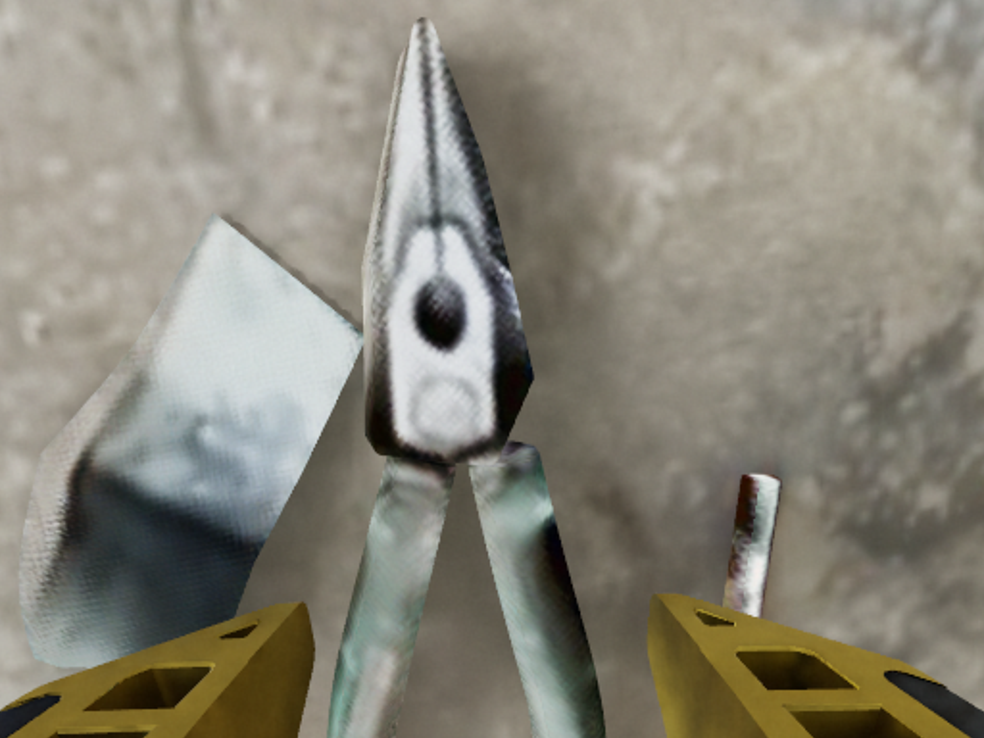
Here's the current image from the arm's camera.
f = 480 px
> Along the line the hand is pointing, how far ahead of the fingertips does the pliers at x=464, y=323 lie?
0.7 centimeters.
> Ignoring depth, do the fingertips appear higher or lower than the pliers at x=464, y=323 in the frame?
Lower.
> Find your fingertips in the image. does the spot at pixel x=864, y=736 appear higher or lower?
Lower.
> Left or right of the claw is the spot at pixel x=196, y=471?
Left.
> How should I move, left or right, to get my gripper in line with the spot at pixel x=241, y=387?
Left.
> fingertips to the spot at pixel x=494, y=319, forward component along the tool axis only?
0.7 centimeters.
